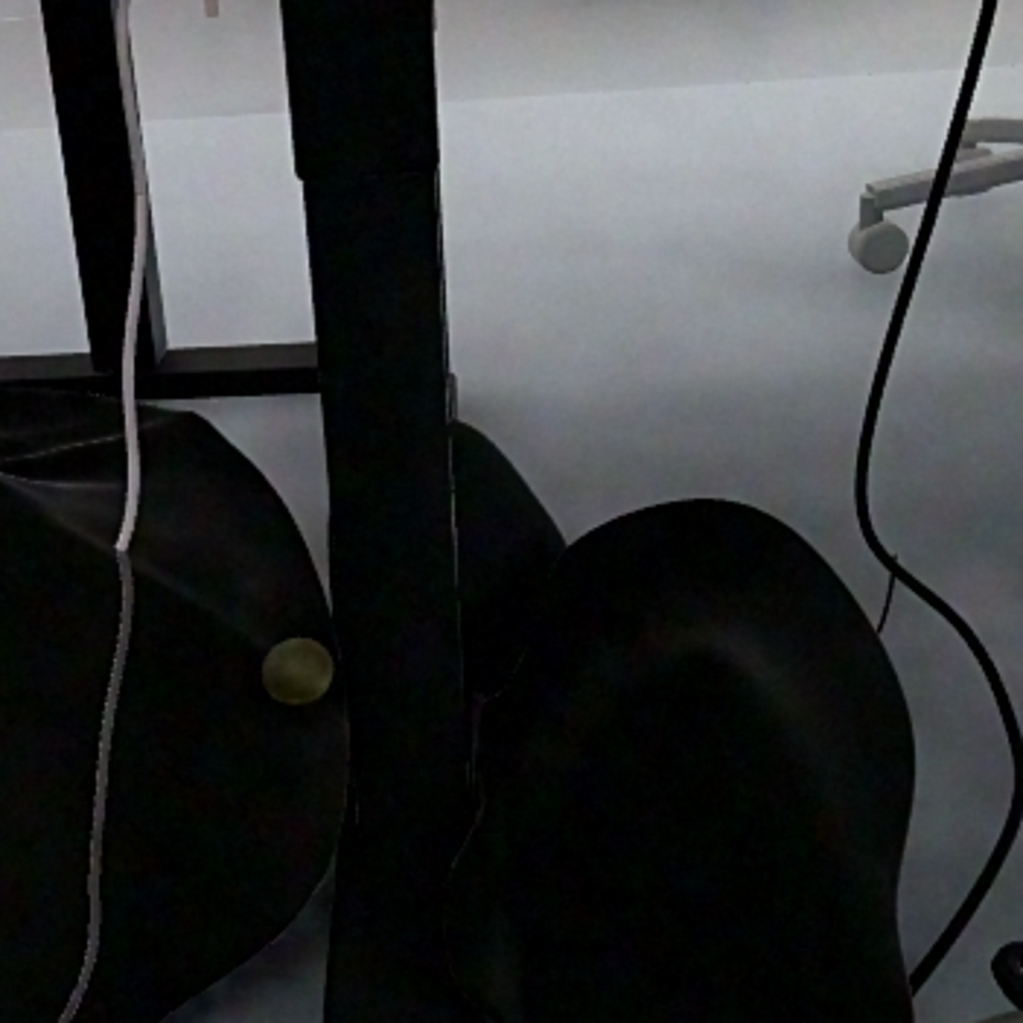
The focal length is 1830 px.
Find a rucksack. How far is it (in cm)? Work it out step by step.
Pixel: (645, 756)
Opposite edges: (481, 800), (914, 800)
Span in pixels = 914 - 481 = 433 px
True span ≈ 24.4 cm
Depth = focal length · true span / span in pixels = 1830 · 24.4 / 433 = 103.1 cm
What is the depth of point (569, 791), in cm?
98.9
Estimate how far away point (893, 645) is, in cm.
132.8
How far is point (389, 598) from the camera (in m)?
1.032
